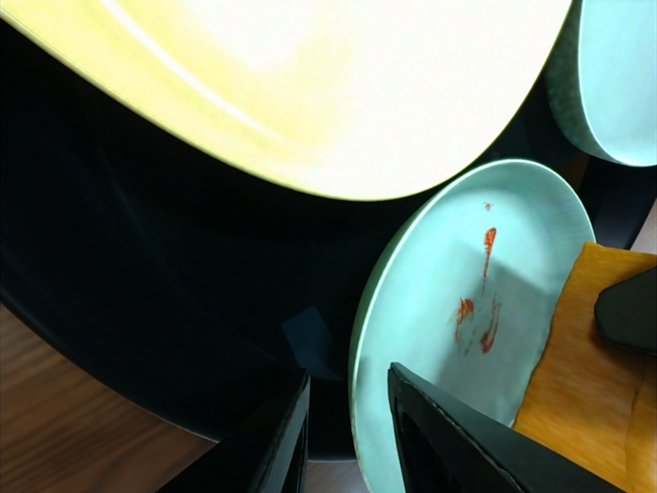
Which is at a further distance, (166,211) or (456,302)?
(456,302)

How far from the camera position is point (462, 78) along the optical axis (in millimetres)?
88

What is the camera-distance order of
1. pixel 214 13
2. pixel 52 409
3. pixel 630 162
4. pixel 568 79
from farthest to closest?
pixel 630 162 → pixel 568 79 → pixel 52 409 → pixel 214 13

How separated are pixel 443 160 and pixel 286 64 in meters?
0.066

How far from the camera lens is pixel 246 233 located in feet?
0.240

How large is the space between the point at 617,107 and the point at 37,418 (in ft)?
1.064

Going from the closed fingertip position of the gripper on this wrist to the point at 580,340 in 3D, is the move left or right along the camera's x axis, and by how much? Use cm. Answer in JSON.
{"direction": "right", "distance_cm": 7.6}

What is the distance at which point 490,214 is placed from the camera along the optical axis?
0.115 metres

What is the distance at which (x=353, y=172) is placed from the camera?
0.237 feet

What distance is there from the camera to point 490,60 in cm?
8.9

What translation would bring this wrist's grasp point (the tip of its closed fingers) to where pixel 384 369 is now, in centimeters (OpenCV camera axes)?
(2.1, 1.1, 2.5)

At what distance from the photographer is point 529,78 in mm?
81

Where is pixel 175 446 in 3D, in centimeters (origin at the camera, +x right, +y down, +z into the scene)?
(-6.7, 8.8, 8.6)

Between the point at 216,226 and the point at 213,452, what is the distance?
0.060 meters

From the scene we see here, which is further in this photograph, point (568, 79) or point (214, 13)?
point (568, 79)

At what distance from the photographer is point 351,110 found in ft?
0.226

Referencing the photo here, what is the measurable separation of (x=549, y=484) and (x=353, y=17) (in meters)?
0.108

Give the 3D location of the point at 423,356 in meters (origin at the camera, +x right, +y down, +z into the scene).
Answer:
(0.050, 0.059, 0.104)

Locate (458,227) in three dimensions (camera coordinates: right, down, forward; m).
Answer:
(0.071, -0.010, 0.106)

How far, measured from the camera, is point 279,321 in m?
0.086

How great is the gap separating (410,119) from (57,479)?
0.195 metres

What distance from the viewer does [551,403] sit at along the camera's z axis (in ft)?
0.207

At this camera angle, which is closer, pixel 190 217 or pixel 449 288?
pixel 190 217

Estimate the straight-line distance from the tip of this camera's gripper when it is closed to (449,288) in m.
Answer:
0.074

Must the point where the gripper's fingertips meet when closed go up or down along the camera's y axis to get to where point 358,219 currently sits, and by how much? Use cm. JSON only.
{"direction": "up", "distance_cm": 6.1}

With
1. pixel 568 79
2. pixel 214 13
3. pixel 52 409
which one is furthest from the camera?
pixel 568 79

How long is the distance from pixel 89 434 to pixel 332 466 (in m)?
0.129
